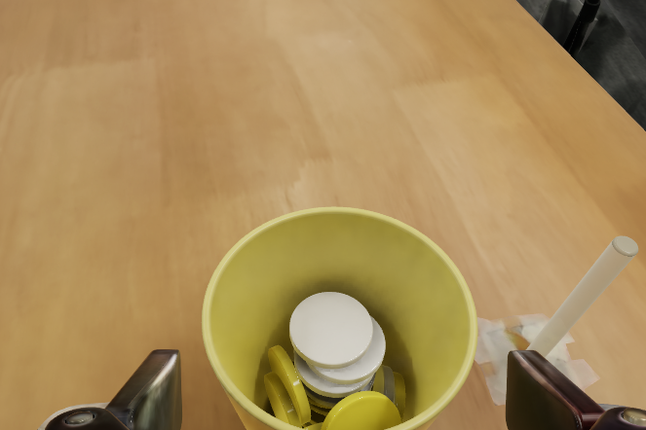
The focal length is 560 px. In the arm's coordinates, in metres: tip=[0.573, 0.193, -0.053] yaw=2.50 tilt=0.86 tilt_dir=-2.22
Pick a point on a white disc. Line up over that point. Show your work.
White disc: pixel (364, 367)
Going straight down, the gripper lands at: (337, 406)
Offset right in the image ≈ 0.009 m
Offset up in the image ≈ 0.012 m
Image right, in the arm's axes = (cos(yaw), sin(yaw)) = (cos(2.50), sin(2.50)) = (-0.801, 0.598)
Image up, in the arm's axes = (-sin(yaw), cos(yaw)) = (-0.598, -0.801)
Move = offset right * image right + offset up * image up = 0.009 * (-0.801, 0.598) + 0.012 * (-0.598, -0.801) = (-0.014, -0.004) m
Goal = tip + move = (0.573, 0.193) + (-0.014, -0.004) = (0.559, 0.189) m
Length of the move = sqrt((-0.014)^2 + (-0.004)^2) = 0.015 m
Already lined up (within 0.02 m)? 0.015 < 0.02, so yes
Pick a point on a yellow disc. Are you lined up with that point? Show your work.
Yellow disc: pixel (276, 385)
Going straight down, the gripper lands at: (337, 406)
Offset right in the image ≈ -0.020 m
Offset up in the image ≈ 0.012 m
Image right, in the arm's axes = (cos(yaw), sin(yaw)) = (cos(2.50), sin(2.50)) = (-0.801, 0.598)
Image up, in the arm's axes = (-sin(yaw), cos(yaw)) = (-0.598, -0.801)
Move = offset right * image right + offset up * image up = -0.020 * (-0.801, 0.598) + 0.012 * (-0.598, -0.801) = (0.009, -0.022) m
Goal = tip + move = (0.573, 0.193) + (0.009, -0.022) = (0.582, 0.171) m
Length of the move = sqrt(0.009^2 + (-0.022)^2) = 0.024 m
Lined up (within 0.02 m)? 0.024 >= 0.02, so no
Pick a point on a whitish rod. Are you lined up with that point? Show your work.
Whitish rod: pixel (549, 339)
Going straight down, the gripper lands at: (337, 406)
Offset right in the image ≈ 0.084 m
Offset up in the image ≈ 0.036 m
Image right, in the arm's axes = (cos(yaw), sin(yaw)) = (cos(2.50), sin(2.50)) = (-0.801, 0.598)
Image up, in the arm's axes = (-sin(yaw), cos(yaw)) = (-0.598, -0.801)
Move = offset right * image right + offset up * image up = 0.084 * (-0.801, 0.598) + 0.036 * (-0.598, -0.801) = (-0.089, 0.021) m
Goal = tip + move = (0.573, 0.193) + (-0.089, 0.021) = (0.484, 0.214) m
Length of the move = sqrt((-0.089)^2 + 0.021^2) = 0.091 m
Lined up (within 0.02 m)? 0.091 >= 0.02, so no
